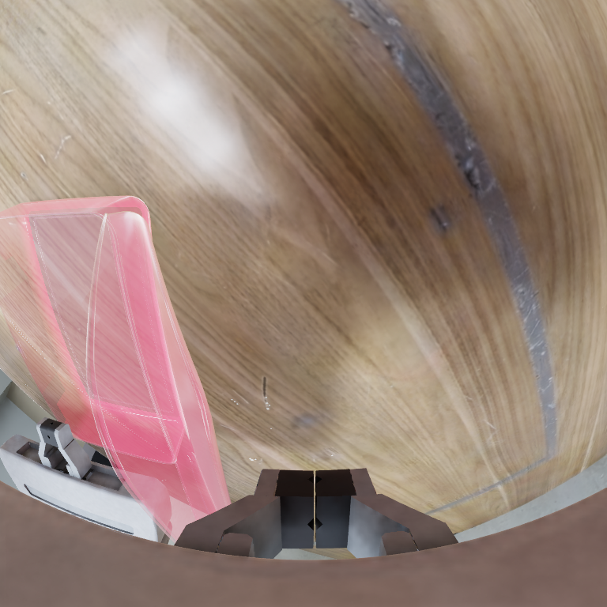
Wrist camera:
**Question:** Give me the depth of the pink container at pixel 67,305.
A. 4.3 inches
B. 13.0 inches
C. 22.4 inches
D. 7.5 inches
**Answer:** D

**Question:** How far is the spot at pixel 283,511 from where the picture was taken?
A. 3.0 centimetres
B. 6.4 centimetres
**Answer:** B

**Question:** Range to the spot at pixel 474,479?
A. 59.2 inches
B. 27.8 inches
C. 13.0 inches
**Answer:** C

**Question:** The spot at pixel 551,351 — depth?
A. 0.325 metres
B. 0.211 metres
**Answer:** B

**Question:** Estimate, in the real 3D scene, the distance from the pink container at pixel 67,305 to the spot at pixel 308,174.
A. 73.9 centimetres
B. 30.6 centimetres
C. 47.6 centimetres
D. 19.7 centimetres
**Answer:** D

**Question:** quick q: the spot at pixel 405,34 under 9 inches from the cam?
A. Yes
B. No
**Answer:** A

